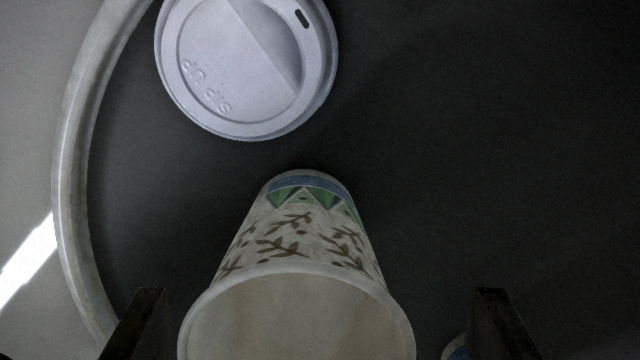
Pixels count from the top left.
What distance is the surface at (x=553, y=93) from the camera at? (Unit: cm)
24.8 centimeters.
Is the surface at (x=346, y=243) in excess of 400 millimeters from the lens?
No.
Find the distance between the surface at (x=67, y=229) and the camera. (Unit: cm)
26.9 centimeters.
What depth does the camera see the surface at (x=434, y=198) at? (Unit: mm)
275 millimeters.
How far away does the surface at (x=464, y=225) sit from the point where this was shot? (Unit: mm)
282 millimeters.
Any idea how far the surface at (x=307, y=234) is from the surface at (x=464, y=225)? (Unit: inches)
5.3 inches.
